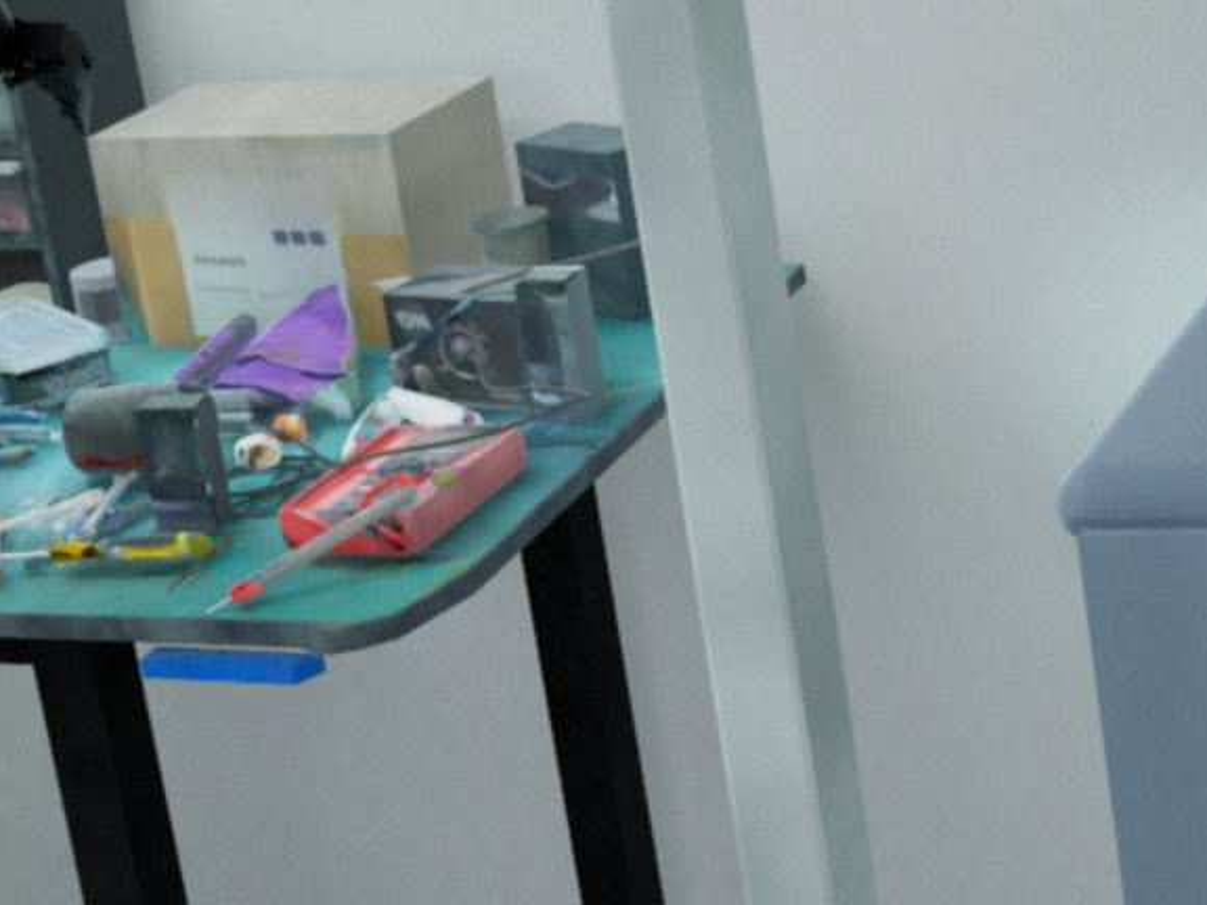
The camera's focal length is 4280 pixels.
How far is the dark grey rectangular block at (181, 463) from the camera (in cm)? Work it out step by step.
Physical size: about 5.4 cm
Opposite edges: (144, 471), (221, 456)
Size in pixels = sqrt((221 - 144)^2 + (471 - 456)^2) = 78 px
Distance from the camera = focal length * physical size / size in pixels = 4280 * 5.4 / 78 = 296.3 cm
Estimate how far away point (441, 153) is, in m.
3.30
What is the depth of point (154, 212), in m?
3.37
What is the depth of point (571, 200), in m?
3.27
